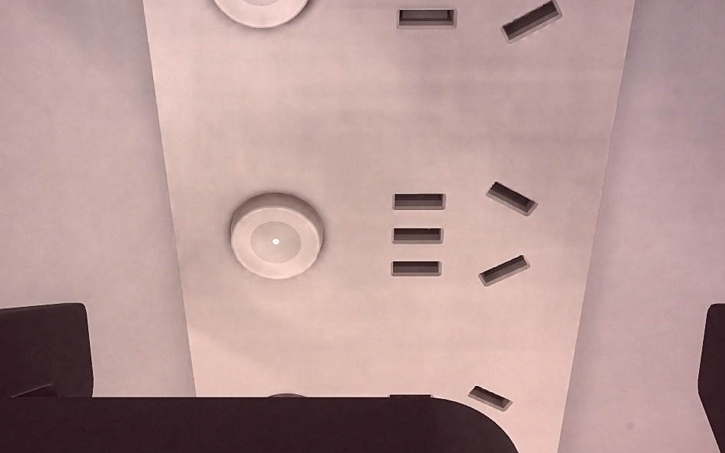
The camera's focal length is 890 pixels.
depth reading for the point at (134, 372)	7.8 in
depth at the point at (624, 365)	7.7 in
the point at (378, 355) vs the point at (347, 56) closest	The point at (347, 56)
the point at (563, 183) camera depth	5.3 in
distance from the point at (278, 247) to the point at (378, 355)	1.1 in
